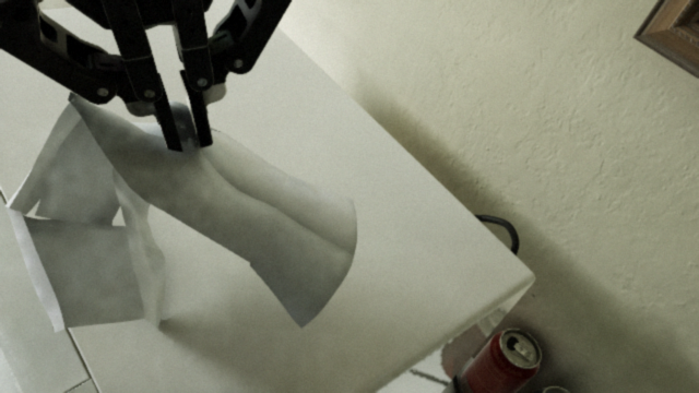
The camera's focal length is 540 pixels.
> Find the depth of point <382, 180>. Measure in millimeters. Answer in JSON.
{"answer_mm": 525}
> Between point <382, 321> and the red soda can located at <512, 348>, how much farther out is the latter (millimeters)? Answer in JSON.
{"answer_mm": 254}
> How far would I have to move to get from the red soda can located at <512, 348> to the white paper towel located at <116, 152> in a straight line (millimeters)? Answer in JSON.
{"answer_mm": 564}
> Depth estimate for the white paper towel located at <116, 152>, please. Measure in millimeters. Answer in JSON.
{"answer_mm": 243}
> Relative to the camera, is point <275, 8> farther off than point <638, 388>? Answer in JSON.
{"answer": false}
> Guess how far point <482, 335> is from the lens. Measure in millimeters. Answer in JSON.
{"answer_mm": 524}
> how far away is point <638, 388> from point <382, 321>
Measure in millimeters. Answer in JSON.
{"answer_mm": 373}
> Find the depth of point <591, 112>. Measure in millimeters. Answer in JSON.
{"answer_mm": 542}
